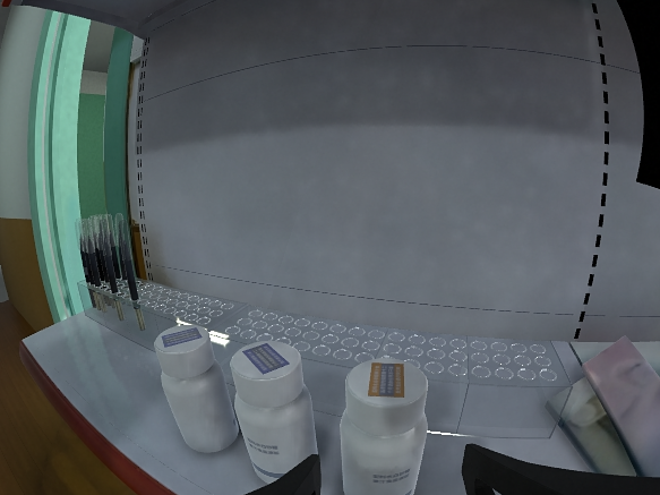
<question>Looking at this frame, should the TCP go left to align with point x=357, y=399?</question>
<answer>yes</answer>
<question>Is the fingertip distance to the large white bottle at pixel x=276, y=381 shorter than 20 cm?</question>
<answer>yes</answer>
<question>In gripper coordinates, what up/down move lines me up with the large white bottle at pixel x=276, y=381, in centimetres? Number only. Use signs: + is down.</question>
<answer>-1.5</answer>
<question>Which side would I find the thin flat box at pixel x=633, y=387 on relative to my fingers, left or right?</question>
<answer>right</answer>
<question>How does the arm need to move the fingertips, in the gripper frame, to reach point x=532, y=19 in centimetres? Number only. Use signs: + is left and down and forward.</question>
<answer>(-17.9, -33.5, 15.3)</answer>
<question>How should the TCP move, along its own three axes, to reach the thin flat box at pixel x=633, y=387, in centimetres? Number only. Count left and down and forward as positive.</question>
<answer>(-22.1, 4.0, 8.3)</answer>
